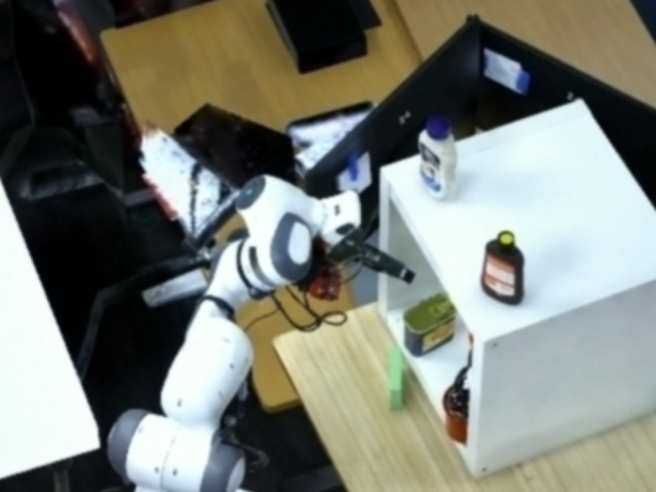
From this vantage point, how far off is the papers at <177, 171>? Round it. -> 5.5 meters
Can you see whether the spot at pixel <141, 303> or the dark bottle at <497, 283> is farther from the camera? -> the spot at pixel <141, 303>
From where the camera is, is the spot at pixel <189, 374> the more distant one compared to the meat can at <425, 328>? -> no
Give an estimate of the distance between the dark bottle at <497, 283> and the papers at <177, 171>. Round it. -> 1.3 meters
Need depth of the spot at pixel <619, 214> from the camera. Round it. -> 4.5 meters
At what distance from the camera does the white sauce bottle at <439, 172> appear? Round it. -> 4.4 meters
